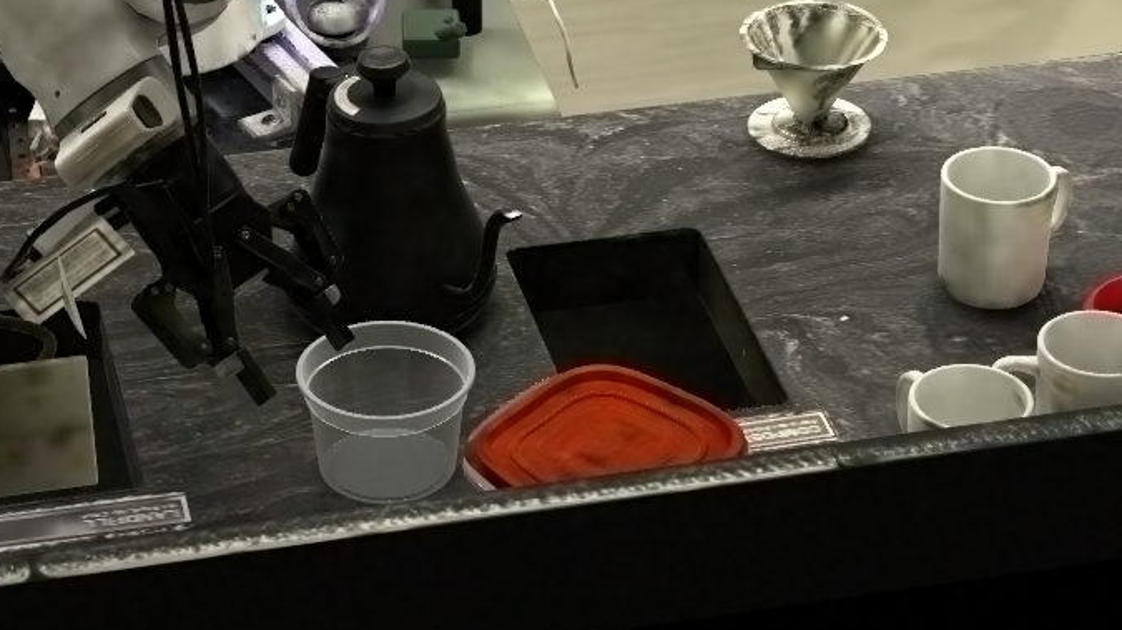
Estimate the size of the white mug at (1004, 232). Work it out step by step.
Real size ≈ 11.6 cm
Edges: (1001, 309), (1008, 147)
Size in pixels = √((1008 - 1001)² + (309 - 147)²) = 162 px
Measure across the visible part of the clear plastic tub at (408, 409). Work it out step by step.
Real size ≈ 9.9 cm
Edges: (310, 412), (462, 412)
Size in pixels = 462 - 310 = 152 px
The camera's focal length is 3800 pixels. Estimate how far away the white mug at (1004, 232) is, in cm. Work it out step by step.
Depth = focal length · real size / size in pixels = 3800 · 11.6 / 162 = 272.1 cm
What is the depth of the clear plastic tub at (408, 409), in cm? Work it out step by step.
Depth = focal length · real size / size in pixels = 3800 · 9.9 / 152 = 247.5 cm
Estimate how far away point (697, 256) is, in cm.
279.4
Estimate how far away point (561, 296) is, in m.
2.788
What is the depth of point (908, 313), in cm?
268.5
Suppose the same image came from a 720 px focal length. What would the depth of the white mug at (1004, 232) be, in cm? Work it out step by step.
Depth = focal length · real size / size in pixels = 720 · 11.6 / 162 = 51.6 cm
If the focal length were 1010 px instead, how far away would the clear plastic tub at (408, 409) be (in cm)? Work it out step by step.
Depth = focal length · real size / size in pixels = 1010 · 9.9 / 152 = 65.8 cm
